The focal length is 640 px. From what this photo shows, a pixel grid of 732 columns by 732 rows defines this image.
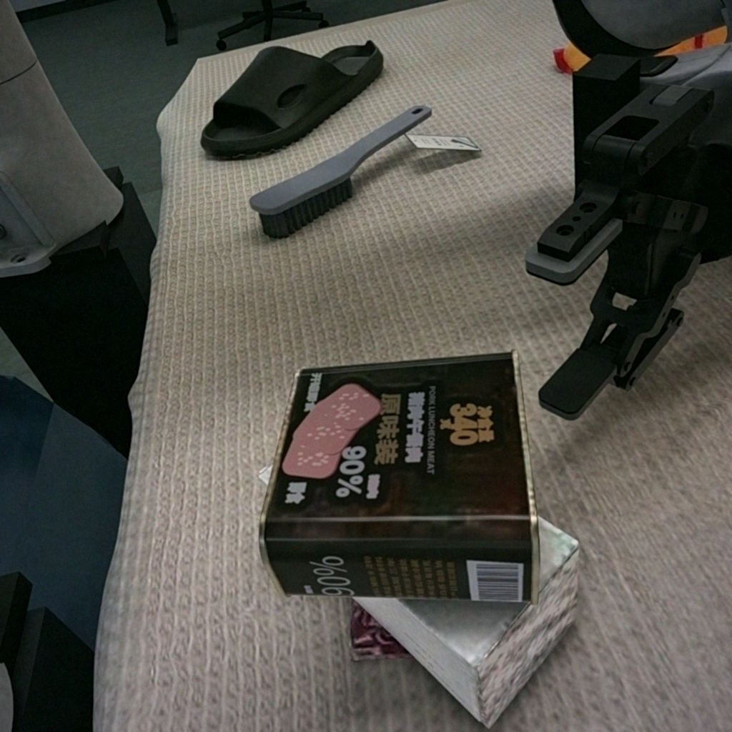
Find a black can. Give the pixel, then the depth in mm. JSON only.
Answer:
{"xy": [377, 466], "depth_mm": 227}

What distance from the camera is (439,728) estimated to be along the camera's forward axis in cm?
25.9

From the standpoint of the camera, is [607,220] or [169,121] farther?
[169,121]

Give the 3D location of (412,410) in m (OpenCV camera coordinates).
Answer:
(0.018, 0.017, 0.243)

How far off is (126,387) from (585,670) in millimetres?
575

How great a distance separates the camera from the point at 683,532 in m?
0.303

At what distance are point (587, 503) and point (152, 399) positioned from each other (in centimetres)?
28.0

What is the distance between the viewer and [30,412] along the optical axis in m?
0.581

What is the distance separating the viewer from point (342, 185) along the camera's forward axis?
575 millimetres

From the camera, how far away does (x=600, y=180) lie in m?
0.255

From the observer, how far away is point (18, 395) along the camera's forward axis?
1.898 feet

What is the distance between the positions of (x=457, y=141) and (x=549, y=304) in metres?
0.246

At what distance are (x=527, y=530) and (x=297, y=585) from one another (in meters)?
0.084

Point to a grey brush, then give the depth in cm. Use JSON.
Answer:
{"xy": [283, 199], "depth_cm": 54.0}

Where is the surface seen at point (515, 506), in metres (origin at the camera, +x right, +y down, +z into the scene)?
(0.048, 0.045, 0.205)

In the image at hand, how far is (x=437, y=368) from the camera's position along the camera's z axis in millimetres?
257

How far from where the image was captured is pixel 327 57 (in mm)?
826

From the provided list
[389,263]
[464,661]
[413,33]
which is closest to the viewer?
[464,661]

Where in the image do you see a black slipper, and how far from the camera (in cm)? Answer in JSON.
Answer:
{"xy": [260, 116], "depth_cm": 73.8}

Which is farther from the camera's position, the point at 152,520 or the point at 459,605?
the point at 152,520
